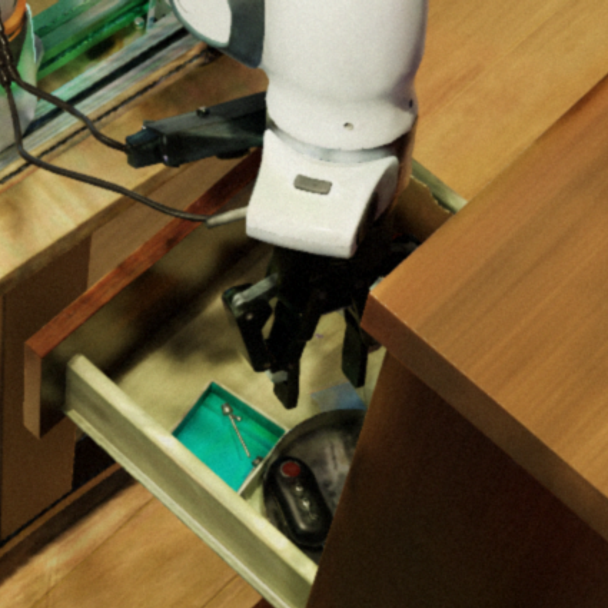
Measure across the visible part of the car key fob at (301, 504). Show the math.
Real span ≈ 6.7 cm
Endpoints: (280, 457), (319, 544)
Span in pixels = √((319 - 280)² + (544 - 457)²) = 95 px
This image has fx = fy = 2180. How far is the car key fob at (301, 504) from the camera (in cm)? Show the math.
Distance = focal length × real span / span in pixels = 2180 × 6.7 / 95 = 153.7 cm
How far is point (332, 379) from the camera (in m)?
1.57
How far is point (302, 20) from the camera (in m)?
1.20
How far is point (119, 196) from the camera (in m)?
1.92
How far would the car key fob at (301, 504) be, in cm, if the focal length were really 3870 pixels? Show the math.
Distance = focal length × real span / span in pixels = 3870 × 6.7 / 95 = 272.9 cm
